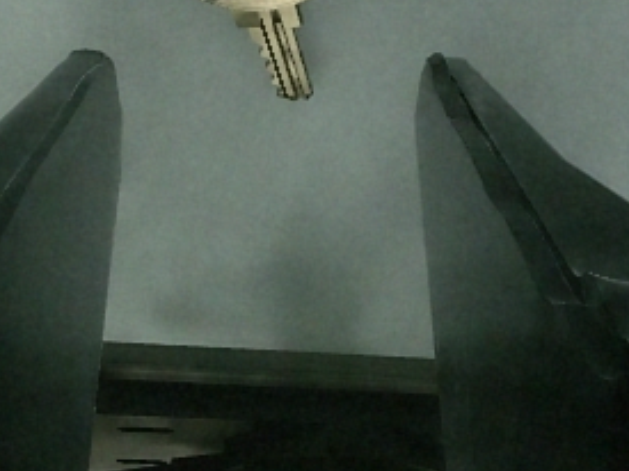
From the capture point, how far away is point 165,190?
220mm

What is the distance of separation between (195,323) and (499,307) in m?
0.193

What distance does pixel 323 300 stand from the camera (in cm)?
27.4

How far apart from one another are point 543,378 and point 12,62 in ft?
0.380

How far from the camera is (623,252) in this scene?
9.1 cm

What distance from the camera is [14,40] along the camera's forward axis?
172 mm

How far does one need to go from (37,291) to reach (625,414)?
5.6 centimetres

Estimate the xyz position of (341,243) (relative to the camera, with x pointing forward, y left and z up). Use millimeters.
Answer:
(242, -5, -2)

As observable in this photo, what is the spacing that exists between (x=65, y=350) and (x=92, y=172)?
0.070 ft

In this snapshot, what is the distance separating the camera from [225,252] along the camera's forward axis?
24.7 cm

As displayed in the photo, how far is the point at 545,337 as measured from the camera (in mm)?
86

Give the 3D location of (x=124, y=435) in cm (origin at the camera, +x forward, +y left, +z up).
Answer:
(34.3, 5.4, -5.7)

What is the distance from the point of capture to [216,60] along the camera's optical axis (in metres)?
0.177

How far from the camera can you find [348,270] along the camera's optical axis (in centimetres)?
25.7

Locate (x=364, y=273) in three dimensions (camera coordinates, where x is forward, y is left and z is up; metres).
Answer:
(0.258, -0.011, -0.008)

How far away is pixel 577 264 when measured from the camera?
89 mm
